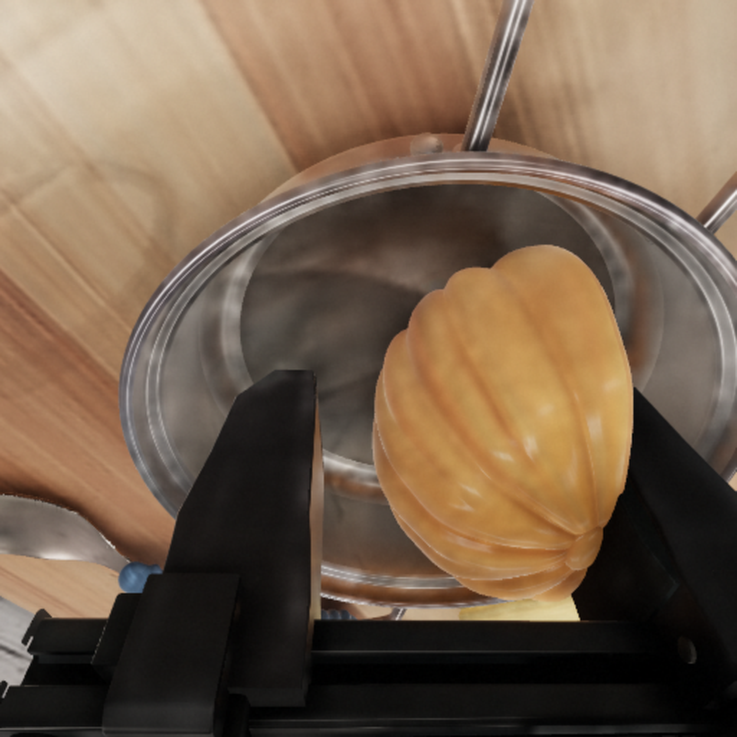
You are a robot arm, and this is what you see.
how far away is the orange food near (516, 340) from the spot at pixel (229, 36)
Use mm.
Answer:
58 mm
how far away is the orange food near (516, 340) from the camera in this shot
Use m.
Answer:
0.066 m
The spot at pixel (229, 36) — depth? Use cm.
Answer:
7.4 cm
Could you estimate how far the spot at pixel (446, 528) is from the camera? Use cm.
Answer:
7.6 cm
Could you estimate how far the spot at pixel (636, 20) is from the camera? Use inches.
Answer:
2.8 in
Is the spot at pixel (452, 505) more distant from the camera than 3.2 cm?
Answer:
Yes
